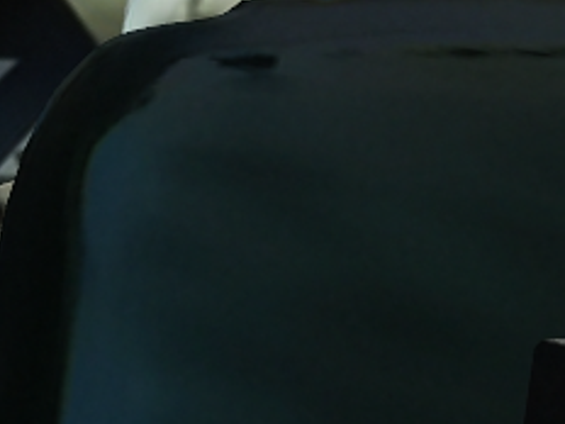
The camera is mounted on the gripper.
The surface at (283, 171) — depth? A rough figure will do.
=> 21 cm.
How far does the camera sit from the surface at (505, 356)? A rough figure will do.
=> 20 cm.
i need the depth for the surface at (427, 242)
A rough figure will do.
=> 21 cm.
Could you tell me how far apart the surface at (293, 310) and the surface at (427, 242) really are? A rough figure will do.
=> 4 cm.
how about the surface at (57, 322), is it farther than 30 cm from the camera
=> No.
